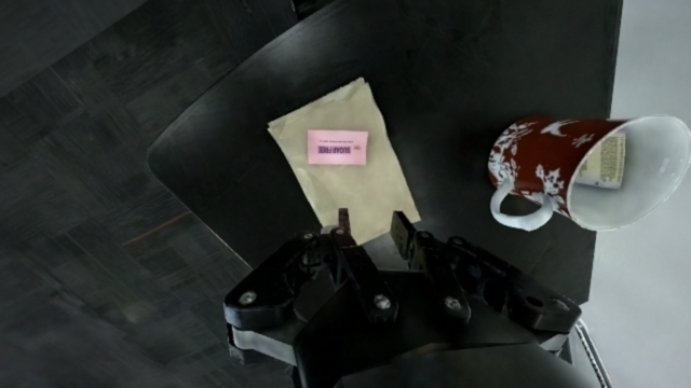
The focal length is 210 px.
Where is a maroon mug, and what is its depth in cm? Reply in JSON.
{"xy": [533, 158], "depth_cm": 19.4}
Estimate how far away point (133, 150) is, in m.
1.157
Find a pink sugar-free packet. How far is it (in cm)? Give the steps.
Pixel: (347, 141)
Edge pixels: (307, 146), (365, 148)
Span in the image = sqrt((365 - 307)**2 + (148 - 146)**2) = 58 px
True span ~ 6.1 cm
Distance = focal length * true span / span in the image = 210 * 6.1 / 58 = 22.1 cm
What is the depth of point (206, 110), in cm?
21.2
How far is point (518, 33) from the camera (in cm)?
20.6
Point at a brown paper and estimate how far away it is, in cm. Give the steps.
Pixel: (380, 185)
Edge pixels: (321, 105), (376, 236)
Span in the image = sqrt((376 - 321)**2 + (236 - 105)**2) = 142 px
True span ~ 16.3 cm
Distance = focal length * true span / span in the image = 210 * 16.3 / 142 = 24.1 cm
